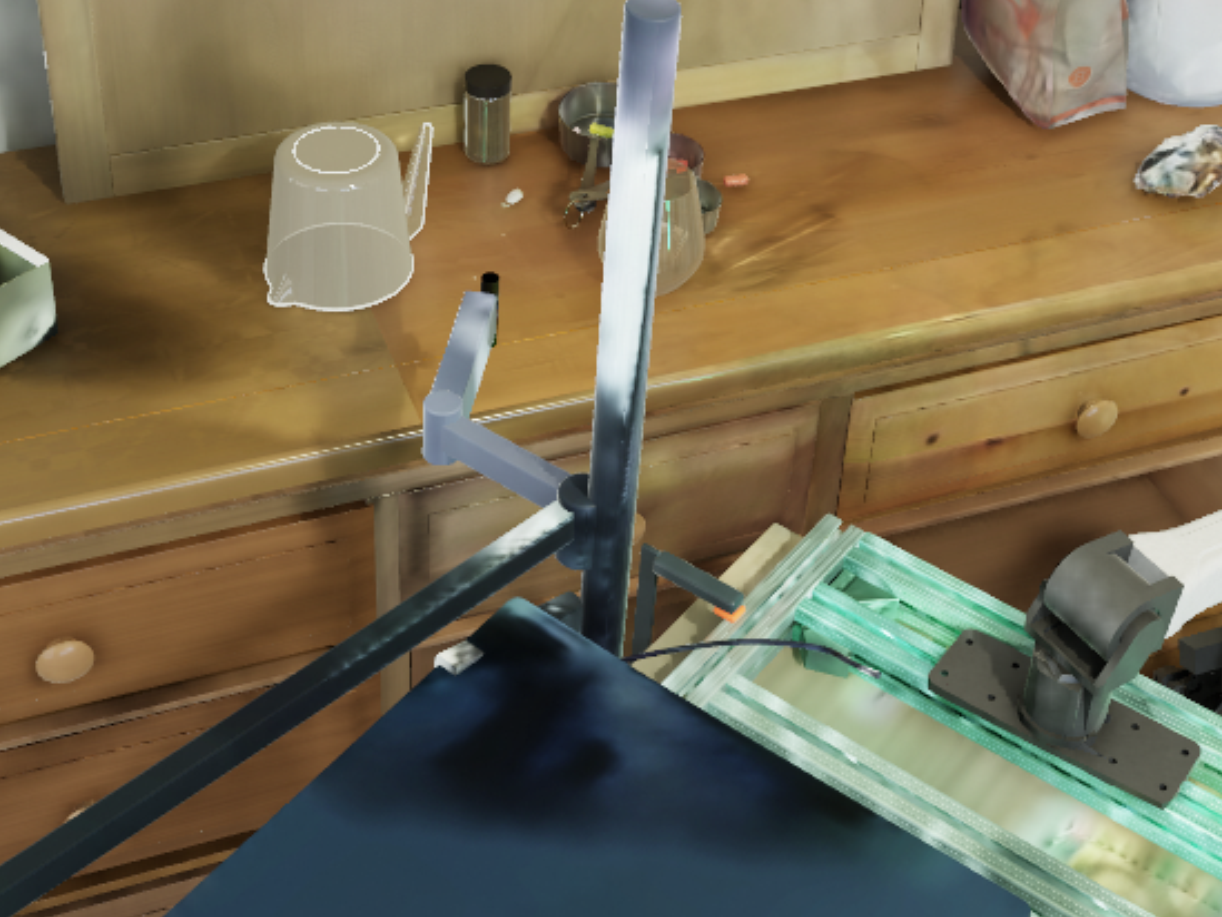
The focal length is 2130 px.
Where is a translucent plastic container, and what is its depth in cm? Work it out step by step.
Location: (332, 228)
Endpoints: (339, 311), (355, 122)
Size in the image = sqrt((355 - 339)**2 + (311 - 122)**2) = 190 px
Real size ~ 16.3 cm
Distance = focal length * real size / size in the image = 2130 * 16.3 / 190 = 182.7 cm
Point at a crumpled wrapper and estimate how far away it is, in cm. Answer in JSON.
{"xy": [1191, 161], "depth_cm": 205.8}
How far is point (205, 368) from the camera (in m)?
1.756
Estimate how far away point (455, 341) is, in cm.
158.0
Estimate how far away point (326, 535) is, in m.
1.794
